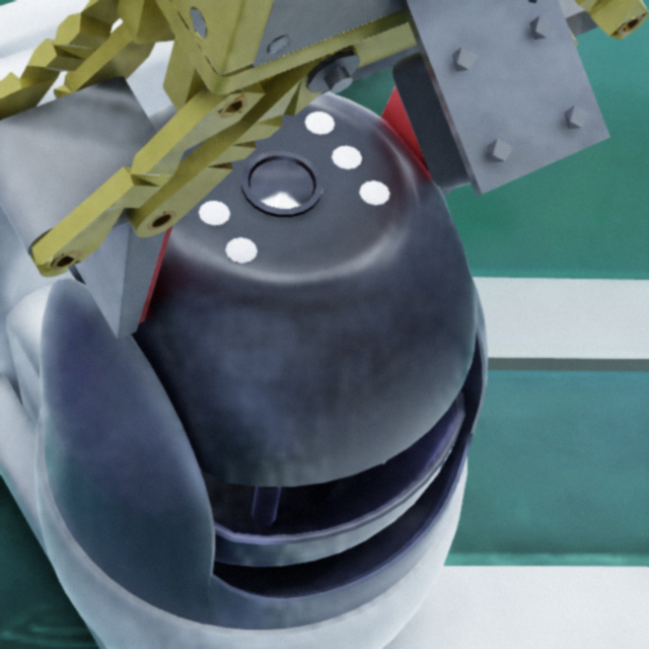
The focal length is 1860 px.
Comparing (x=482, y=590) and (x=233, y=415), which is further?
(x=482, y=590)

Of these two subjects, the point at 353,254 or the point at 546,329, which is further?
the point at 546,329

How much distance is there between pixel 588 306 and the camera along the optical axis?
652mm

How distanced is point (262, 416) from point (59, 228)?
0.275 feet

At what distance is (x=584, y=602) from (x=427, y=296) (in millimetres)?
187

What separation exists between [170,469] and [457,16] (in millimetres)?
147

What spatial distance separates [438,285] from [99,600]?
0.130 m

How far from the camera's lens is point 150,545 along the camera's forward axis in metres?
0.436

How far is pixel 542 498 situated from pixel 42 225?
297 mm

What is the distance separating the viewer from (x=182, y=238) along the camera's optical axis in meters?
0.397

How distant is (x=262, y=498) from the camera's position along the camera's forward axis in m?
0.443

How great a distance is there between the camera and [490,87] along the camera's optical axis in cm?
30.7

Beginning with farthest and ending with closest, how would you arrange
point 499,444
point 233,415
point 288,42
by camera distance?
point 499,444 > point 233,415 > point 288,42

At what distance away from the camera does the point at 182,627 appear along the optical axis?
1.509ft

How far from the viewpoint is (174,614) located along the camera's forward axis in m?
0.460

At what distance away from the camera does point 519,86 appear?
309mm

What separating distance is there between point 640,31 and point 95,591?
1.357ft

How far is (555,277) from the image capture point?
0.671 meters

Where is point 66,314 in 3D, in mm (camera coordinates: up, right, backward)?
(2, -59, -428)

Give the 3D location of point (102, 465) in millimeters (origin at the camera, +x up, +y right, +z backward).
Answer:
(-32, -50, -424)

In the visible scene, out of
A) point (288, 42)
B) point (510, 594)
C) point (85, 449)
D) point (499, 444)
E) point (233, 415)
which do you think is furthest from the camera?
point (499, 444)

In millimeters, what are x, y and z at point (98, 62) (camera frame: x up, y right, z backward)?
(49, -42, -345)

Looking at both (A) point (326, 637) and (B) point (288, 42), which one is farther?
(A) point (326, 637)
